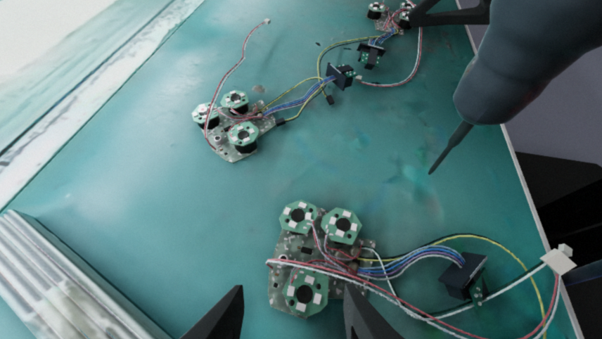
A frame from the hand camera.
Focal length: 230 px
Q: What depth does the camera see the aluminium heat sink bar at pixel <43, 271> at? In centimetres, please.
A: 11.7cm
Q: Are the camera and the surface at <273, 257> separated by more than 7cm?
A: yep
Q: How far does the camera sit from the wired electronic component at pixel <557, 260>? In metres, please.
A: 0.090m
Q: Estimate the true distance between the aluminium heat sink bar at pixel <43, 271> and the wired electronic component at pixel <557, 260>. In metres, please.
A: 0.227m
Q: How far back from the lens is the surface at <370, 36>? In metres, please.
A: 0.242m
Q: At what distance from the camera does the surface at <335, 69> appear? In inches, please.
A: 7.1in
